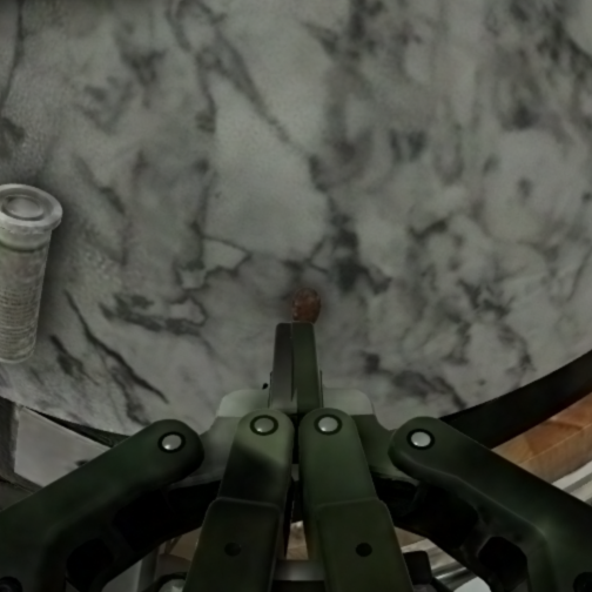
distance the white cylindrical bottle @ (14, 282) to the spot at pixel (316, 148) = 5.4 inches
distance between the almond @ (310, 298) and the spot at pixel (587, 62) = 6.3 inches
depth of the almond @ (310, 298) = 6.5 inches
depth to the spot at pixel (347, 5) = 4.6 inches
